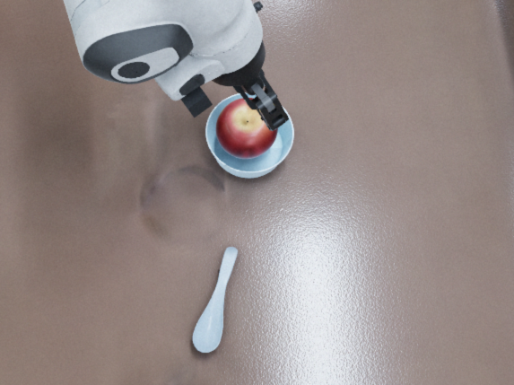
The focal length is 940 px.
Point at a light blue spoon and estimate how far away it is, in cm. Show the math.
Position in the image: (212, 328)
Edge pixels: (201, 351), (236, 248)
Size in pixels = √((236 - 201)² + (351 - 248)²) = 109 px
Actual size ≈ 14.4 cm
Depth = focal length × actual size / size in pixels = 940 × 14.4 / 109 = 124.2 cm
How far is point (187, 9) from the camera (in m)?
0.89
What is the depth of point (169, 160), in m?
1.28
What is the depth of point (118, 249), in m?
1.24
